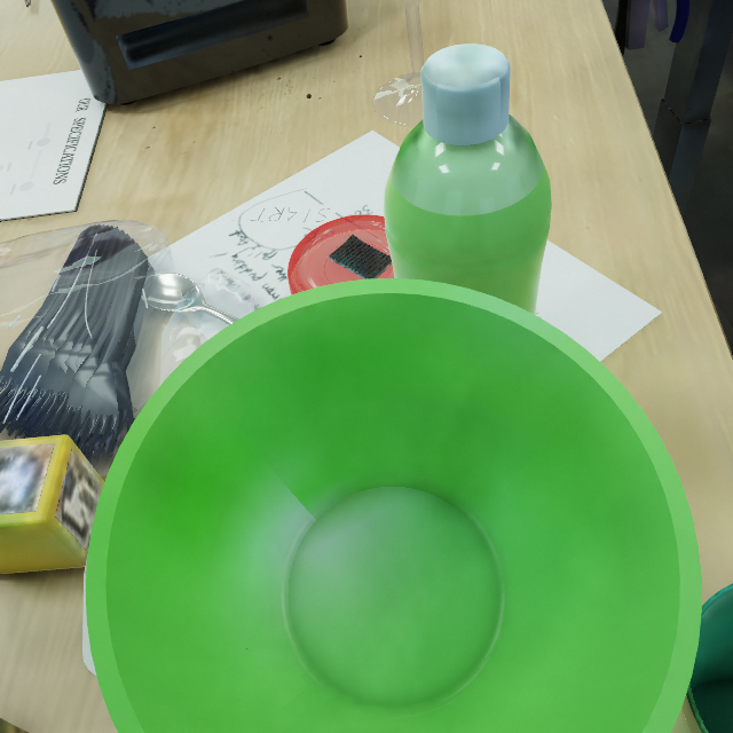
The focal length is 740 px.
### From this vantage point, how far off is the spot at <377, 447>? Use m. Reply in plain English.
The camera sees the spot at <377, 447> at a depth of 0.259 meters.

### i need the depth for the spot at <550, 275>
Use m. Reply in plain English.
The depth of the spot at <550, 275> is 0.477 meters.

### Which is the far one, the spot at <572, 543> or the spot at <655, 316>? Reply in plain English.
Of the two, the spot at <572, 543> and the spot at <655, 316>, the farther is the spot at <655, 316>.

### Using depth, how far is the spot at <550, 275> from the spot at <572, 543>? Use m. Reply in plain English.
The actual distance between the spot at <550, 275> and the spot at <572, 543> is close to 0.282 meters.

